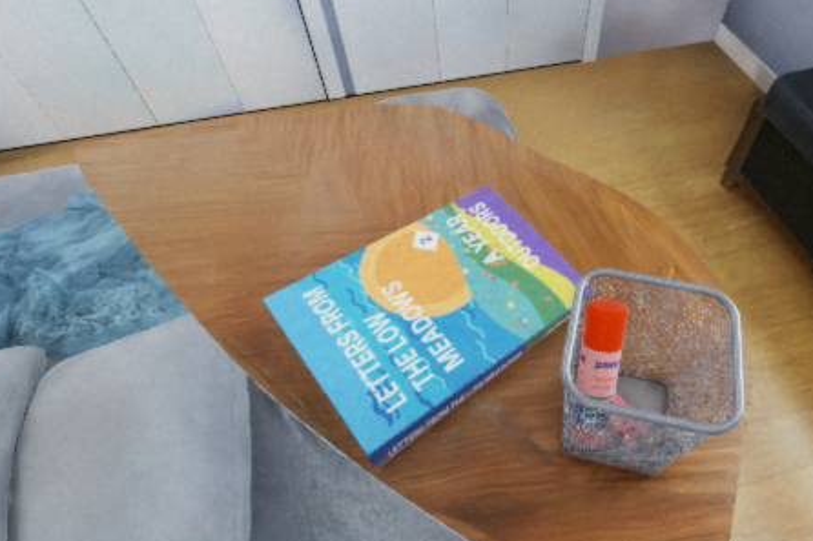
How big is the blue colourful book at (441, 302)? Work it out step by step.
Actual size ≈ 23.5 cm
Edges: (319, 385), (541, 235)
Apparent size = √((541 − 319)² + (385 − 235)²) = 268 px
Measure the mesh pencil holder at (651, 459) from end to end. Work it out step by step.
Actual size ≈ 10.3 cm
Edges: (561, 359), (743, 392)
Apparent size = √((743 − 561)² + (392 − 359)²) = 185 px
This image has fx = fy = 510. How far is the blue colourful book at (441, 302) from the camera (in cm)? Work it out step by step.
Depth = focal length × actual size ÷ apparent size = 510 × 23.5 ÷ 268 = 44.7 cm
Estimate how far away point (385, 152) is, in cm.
60.7
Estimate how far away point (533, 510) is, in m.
0.370
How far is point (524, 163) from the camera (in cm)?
59.2
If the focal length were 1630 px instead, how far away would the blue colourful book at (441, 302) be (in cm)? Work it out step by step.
Depth = focal length × actual size ÷ apparent size = 1630 × 23.5 ÷ 268 = 142.9 cm
